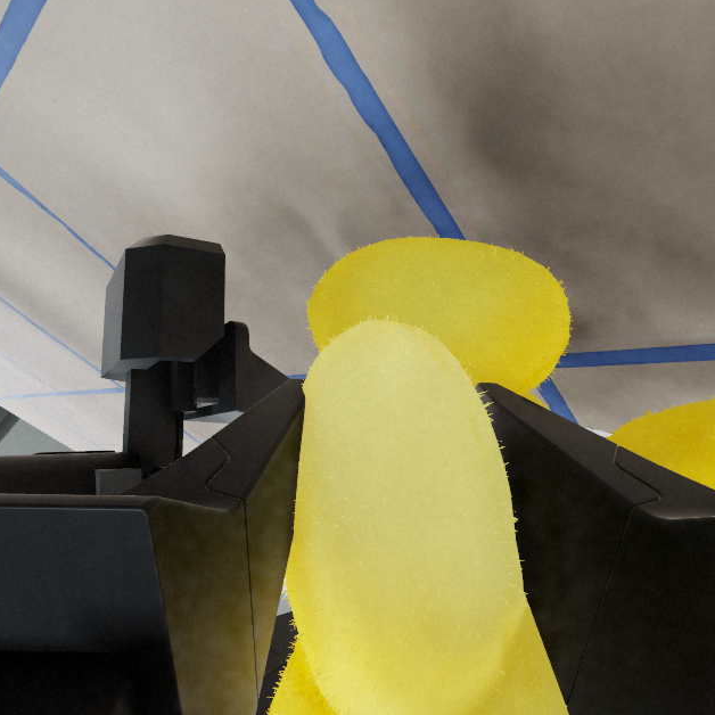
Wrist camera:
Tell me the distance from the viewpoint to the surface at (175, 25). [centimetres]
17.3 centimetres.
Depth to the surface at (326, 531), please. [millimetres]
85 millimetres.
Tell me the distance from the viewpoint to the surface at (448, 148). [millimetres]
172 millimetres.
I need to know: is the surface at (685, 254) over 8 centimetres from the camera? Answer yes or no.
Yes.
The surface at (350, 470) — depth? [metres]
0.084 metres.
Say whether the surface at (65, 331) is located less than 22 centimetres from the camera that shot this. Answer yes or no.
No.
